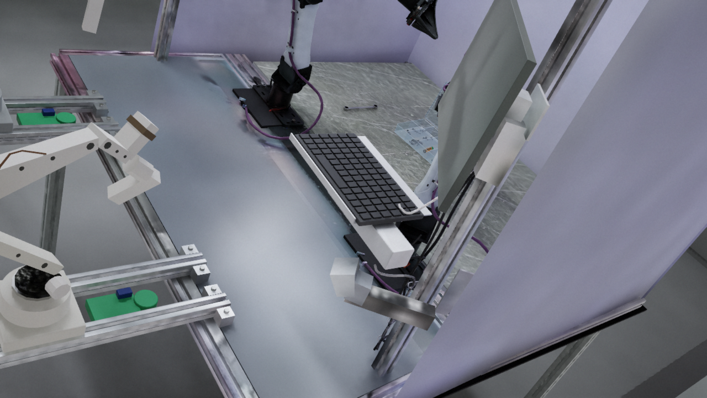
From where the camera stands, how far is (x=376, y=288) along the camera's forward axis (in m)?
1.00

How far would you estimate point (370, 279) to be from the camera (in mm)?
956

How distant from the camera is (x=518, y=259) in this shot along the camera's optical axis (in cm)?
108.3

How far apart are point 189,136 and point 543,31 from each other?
1.15 meters

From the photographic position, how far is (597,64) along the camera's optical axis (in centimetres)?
192.6

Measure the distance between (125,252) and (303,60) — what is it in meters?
1.00

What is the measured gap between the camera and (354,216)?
1009 mm

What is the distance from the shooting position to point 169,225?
136.4 centimetres

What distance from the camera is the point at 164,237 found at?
1.33 m

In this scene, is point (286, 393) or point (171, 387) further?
point (171, 387)

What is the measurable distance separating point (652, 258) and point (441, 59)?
42.42 inches

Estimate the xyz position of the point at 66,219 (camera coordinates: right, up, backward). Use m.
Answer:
(-1.004, -0.071, -2.292)

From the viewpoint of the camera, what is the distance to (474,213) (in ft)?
3.28

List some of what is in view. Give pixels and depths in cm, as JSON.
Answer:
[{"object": "computer keyboard", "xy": [358, 179], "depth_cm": 109.1}]

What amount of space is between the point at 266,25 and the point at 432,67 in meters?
0.68

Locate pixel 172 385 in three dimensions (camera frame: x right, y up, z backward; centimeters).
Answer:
(-53.3, -55.0, -193.2)

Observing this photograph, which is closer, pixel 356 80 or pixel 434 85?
pixel 356 80

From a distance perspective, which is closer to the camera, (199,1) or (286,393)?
(286,393)
